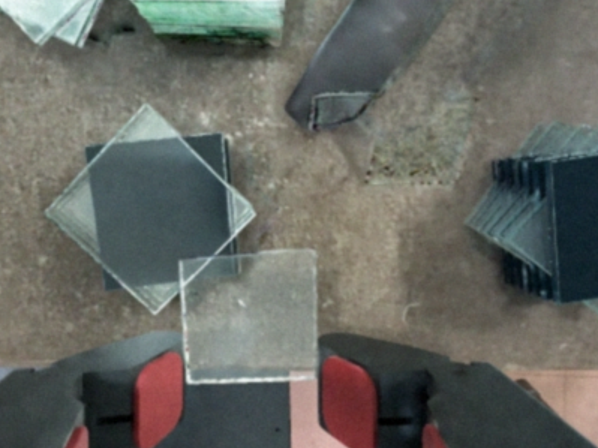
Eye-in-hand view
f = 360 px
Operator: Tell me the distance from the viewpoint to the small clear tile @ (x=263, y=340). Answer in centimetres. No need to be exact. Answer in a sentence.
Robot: The depth is 17 cm.
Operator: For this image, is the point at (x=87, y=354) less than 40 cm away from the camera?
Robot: yes
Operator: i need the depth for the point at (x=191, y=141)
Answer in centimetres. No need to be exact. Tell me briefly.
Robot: Somewhere near 21 cm.
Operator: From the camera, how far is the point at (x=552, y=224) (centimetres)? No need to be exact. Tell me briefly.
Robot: Looks like 21 cm.
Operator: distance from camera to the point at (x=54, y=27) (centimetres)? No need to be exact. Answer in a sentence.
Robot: The camera is 22 cm from the point at (x=54, y=27).
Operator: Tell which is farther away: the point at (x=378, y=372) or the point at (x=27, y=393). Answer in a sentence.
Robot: I'd go with the point at (x=378, y=372).
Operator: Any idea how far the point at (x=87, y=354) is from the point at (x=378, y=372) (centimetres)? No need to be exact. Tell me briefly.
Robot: Estimated: 12 cm.
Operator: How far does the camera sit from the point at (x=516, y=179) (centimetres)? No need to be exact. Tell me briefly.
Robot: Close to 24 cm.
